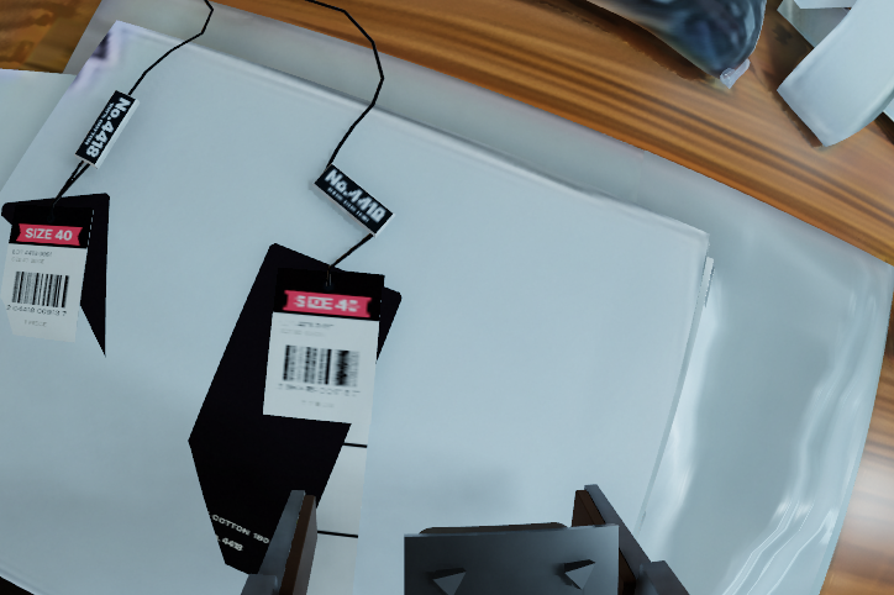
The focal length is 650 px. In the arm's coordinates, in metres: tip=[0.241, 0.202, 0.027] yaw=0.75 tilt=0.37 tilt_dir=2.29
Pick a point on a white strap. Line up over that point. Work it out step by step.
White strap: pixel (882, 33)
Going straight down, the gripper lands at: (438, 499)
Error right in the picture ≈ 0.220 m
Error up in the picture ≈ 0.189 m
Picture right, in the arm's axes = (cos(yaw), sin(yaw)) = (cos(0.75), sin(0.75)) = (0.732, 0.682)
Picture up, in the arm's axes = (-sin(yaw), cos(yaw)) = (-0.682, 0.732)
Move = error right × picture right + error up × picture up = 0.220 × (0.732, 0.682) + 0.189 × (-0.682, 0.732) = (0.032, 0.288) m
Target = tip + move = (0.241, 0.202) + (0.032, 0.288) = (0.273, 0.490) m
Length of the move = √(0.032² + 0.288²) = 0.290 m
Lined up to begin with (within 0.02 m)? 0.290 ≥ 0.02, so no
